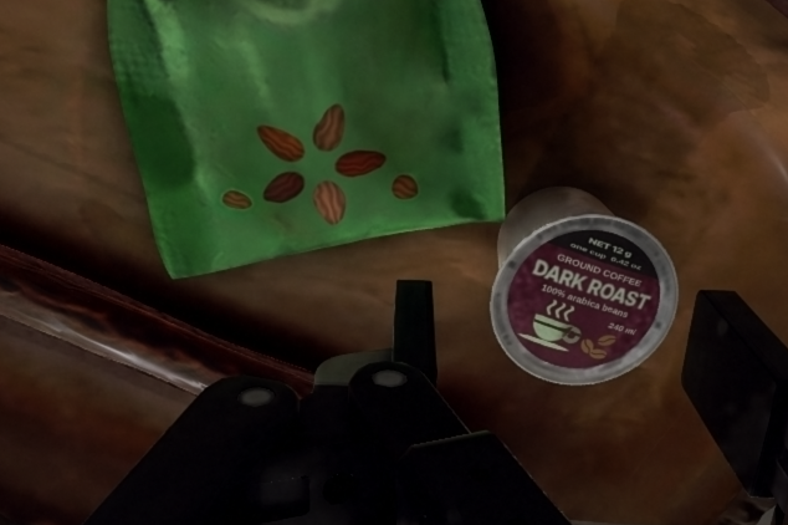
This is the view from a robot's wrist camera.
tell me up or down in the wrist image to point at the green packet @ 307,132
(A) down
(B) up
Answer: (B) up
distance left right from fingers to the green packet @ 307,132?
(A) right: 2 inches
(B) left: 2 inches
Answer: (B) left: 2 inches
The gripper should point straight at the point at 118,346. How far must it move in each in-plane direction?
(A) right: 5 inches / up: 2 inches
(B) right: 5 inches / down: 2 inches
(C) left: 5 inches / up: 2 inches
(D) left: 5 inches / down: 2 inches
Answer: (D) left: 5 inches / down: 2 inches
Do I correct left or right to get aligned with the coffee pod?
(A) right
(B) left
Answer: (A) right
